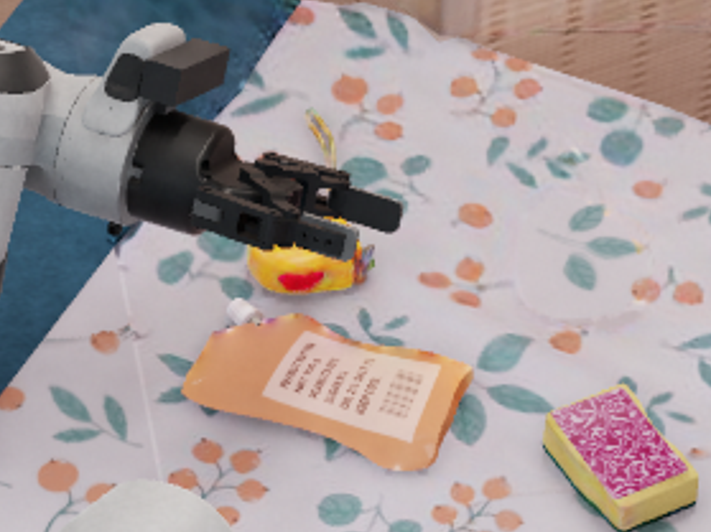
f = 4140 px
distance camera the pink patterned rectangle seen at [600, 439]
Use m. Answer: 2.78 m
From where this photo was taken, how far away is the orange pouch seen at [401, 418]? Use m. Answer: 2.81 m
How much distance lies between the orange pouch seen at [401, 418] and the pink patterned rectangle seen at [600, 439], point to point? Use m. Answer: 0.14 m
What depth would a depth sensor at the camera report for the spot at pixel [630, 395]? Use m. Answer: 2.82 m
